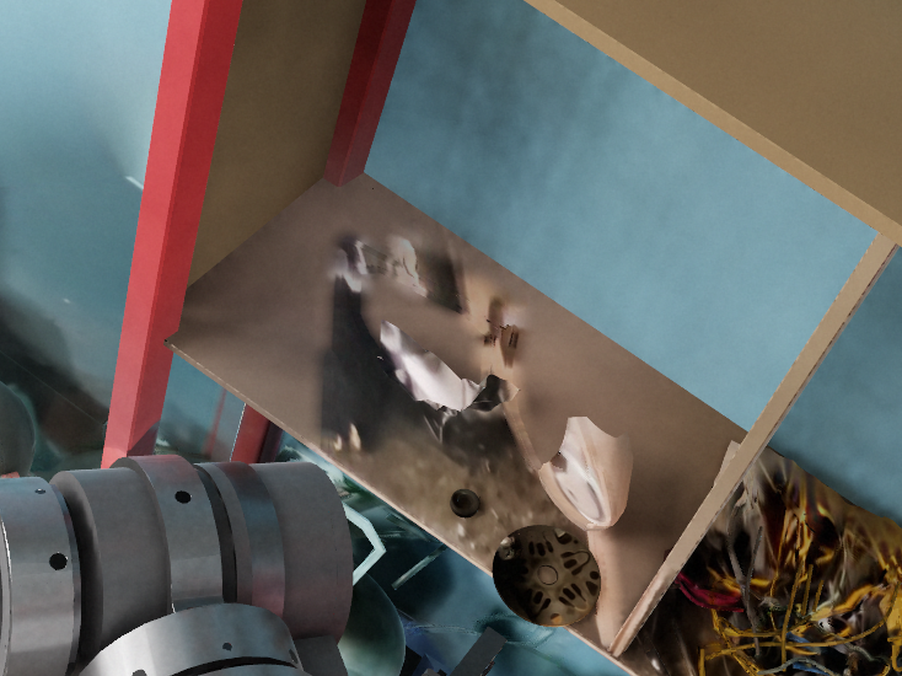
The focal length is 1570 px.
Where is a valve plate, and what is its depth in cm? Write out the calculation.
Position in the image: (522, 578)
Endpoints: (493, 575), (600, 575)
Span in the image = 600 - 493 = 107 px
Physical span: about 10.3 cm
Depth = focal length * physical span / span in the image = 1570 * 10.3 / 107 = 151.1 cm
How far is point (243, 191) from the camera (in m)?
1.50
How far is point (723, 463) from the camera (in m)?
1.58
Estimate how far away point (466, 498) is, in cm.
146.4
